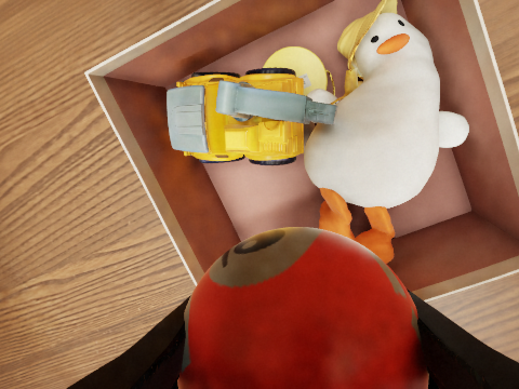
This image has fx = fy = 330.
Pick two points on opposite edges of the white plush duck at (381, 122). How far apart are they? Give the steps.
Actual span: about 13.4 cm
Edge pixels: (319, 225), (429, 44)
Span in pixels = sqrt((429 - 319)^2 + (225 - 44)^2) = 212 px
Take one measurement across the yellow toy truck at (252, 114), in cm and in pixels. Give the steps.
Actual span: about 6.2 cm
Edge pixels: (252, 69), (252, 163)
Span in pixels = 163 - 69 = 94 px
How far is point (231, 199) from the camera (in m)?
0.28
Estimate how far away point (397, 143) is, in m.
0.17
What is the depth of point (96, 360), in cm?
33.7
